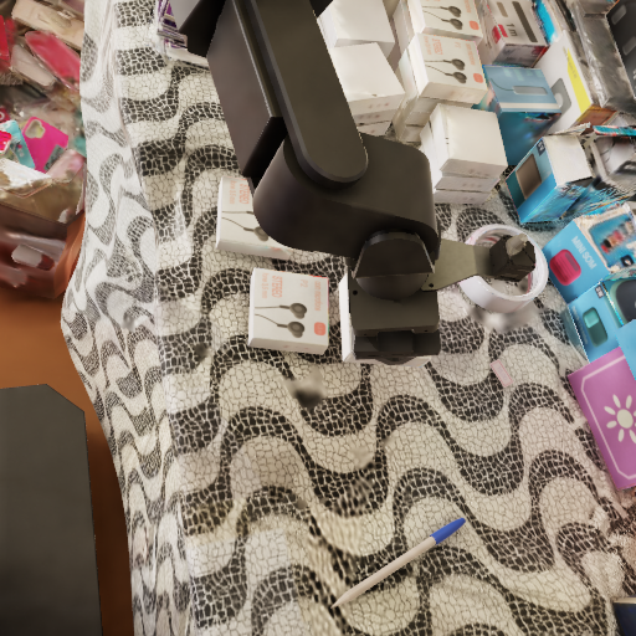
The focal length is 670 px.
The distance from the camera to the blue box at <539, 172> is 75.7 cm.
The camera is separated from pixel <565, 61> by 76.0 cm.
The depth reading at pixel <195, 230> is 67.6 cm.
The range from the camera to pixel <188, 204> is 68.4 cm.
